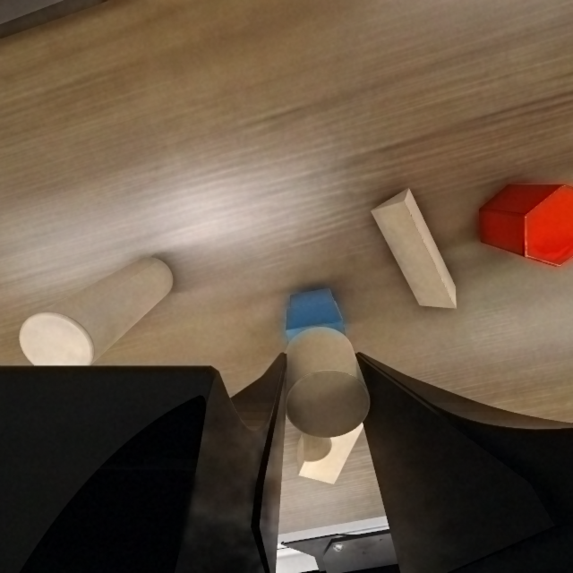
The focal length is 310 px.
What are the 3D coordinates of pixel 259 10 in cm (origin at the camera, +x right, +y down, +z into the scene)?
(-1.4, -14.5, 16.1)

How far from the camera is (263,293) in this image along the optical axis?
21.1 cm

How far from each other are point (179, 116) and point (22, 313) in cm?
17.7

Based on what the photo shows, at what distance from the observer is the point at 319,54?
16.7cm

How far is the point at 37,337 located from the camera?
0.399ft

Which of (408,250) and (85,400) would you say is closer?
(85,400)

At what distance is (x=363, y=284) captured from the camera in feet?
0.685

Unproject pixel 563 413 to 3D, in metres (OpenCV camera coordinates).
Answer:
(0.220, 0.101, 0.243)

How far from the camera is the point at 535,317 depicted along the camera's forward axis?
21.6 centimetres

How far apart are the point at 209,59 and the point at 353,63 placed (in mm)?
79

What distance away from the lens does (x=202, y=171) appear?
0.611ft

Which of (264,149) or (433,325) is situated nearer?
(264,149)

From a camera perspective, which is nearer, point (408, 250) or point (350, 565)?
point (408, 250)

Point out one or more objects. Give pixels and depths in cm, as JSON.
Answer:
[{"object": "tall plain wooden cylinder", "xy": [85, 335], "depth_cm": 12.1}, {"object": "red hexagonal block", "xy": [537, 226], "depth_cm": 15.6}, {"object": "short plain wooden cylinder", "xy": [321, 384], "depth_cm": 10.2}, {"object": "plain wooden triangular prism", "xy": [427, 265], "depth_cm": 18.5}]

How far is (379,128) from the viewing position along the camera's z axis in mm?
178

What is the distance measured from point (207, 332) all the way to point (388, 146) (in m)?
0.170

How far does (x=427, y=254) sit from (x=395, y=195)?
0.138 feet

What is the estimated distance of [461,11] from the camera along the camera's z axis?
16.0 centimetres
